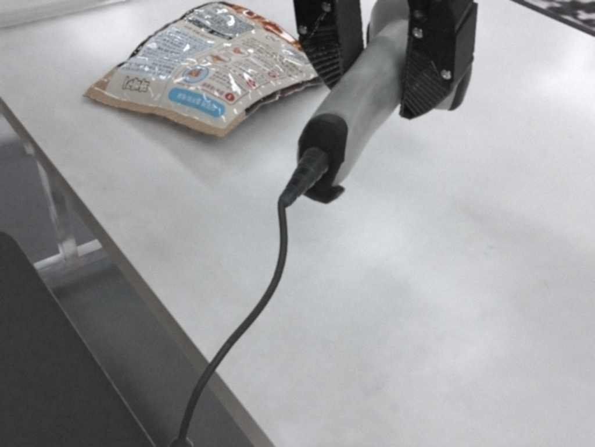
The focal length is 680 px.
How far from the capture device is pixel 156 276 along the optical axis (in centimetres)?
44.8

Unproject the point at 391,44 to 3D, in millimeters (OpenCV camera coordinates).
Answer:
(51, -98, 370)

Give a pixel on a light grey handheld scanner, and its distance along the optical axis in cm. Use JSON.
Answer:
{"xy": [354, 107], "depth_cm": 34.3}

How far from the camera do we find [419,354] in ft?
1.337

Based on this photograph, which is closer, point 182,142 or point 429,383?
point 429,383

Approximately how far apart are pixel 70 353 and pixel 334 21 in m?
0.654

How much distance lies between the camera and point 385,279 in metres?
0.456

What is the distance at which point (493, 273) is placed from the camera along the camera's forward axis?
1.525 ft

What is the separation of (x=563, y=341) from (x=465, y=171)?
18.0cm

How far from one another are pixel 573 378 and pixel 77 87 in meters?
0.488

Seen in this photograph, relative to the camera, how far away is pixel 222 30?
661 millimetres

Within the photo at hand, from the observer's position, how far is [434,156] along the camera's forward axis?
1.877 feet

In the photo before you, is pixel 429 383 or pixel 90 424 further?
pixel 90 424

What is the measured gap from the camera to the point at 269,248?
0.474 meters

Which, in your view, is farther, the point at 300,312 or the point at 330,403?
the point at 300,312

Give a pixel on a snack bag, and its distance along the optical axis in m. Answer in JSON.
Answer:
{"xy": [232, 65], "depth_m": 0.587}

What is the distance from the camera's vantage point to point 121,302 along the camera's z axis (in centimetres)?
143.8

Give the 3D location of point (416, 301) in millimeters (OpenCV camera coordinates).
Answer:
(78, 51, 441)

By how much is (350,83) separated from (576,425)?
0.737 ft
